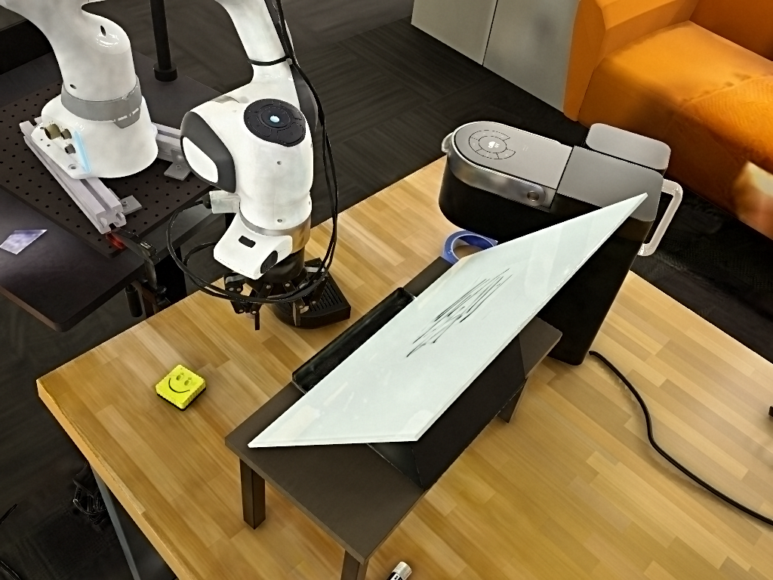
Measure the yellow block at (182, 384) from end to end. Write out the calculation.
True span: about 5.4 cm
Edges: (166, 401), (194, 373)
Span in the image = sqrt((194 - 166)^2 + (401 - 373)^2) = 40 px
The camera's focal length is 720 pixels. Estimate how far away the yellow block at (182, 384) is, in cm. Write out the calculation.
Depth = focal length * true span / span in the image = 720 * 5.4 / 40 = 97.2 cm
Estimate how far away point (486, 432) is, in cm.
104.3
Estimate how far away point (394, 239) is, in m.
1.304
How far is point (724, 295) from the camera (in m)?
2.381
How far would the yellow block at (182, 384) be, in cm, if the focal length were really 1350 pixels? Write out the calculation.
Depth = focal length * true span / span in the image = 1350 * 5.4 / 40 = 182.3 cm
